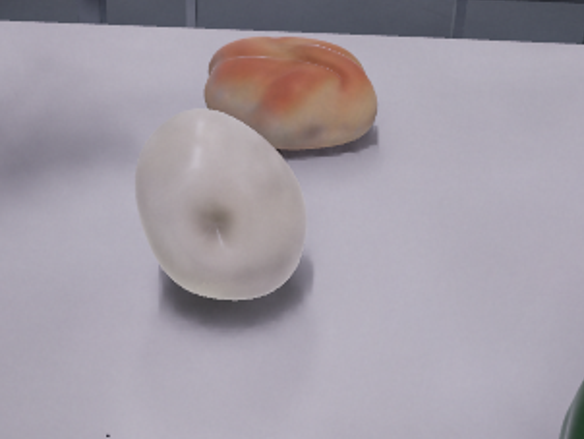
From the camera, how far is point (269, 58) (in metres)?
0.525

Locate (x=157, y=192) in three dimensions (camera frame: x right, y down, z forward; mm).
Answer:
(-49, -10, 353)

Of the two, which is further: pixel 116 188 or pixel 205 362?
pixel 116 188

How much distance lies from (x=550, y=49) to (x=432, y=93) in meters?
0.129

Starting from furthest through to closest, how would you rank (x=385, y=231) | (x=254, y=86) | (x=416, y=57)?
(x=416, y=57), (x=254, y=86), (x=385, y=231)

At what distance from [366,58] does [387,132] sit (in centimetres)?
11.5

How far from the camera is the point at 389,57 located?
25.73 inches

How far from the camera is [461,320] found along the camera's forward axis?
1.298 feet

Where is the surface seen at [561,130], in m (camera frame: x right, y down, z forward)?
(0.157, -0.052, 0.562)

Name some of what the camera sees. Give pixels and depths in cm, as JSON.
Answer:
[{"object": "orange bread roll", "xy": [321, 101], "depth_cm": 50.5}, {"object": "white pear", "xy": [198, 184], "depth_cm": 35.2}]

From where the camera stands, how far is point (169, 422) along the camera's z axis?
0.335 meters

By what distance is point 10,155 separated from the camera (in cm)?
50.5

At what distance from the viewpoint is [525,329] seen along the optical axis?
0.392 m

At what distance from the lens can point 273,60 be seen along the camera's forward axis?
523 mm

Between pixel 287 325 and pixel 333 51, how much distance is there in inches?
8.08

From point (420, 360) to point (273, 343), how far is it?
0.188ft

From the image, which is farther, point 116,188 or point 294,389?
point 116,188

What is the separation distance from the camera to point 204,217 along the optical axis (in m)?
0.359
